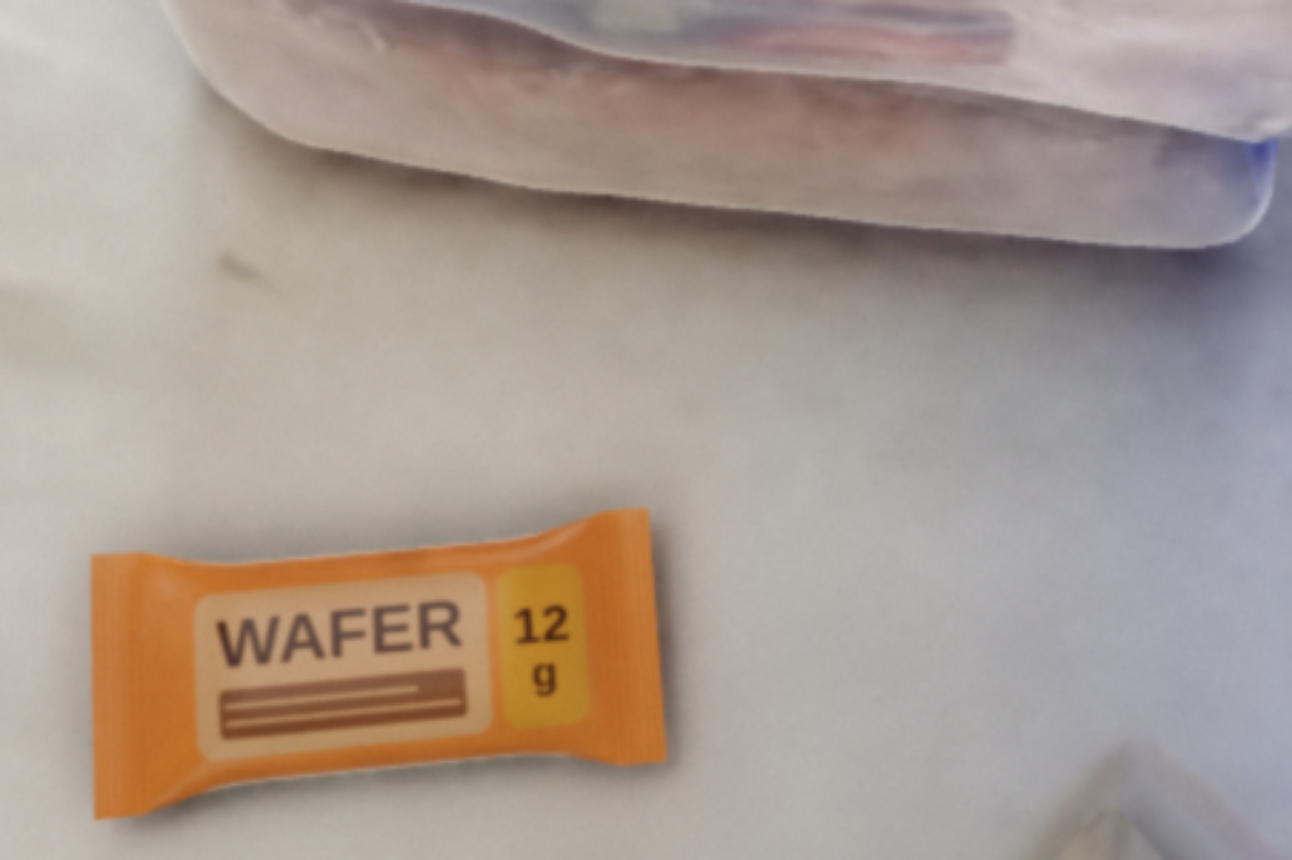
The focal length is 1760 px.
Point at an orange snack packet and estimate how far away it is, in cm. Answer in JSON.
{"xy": [570, 604], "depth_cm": 30.3}
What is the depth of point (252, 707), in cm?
29.1
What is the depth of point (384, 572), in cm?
29.9
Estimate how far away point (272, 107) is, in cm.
30.9
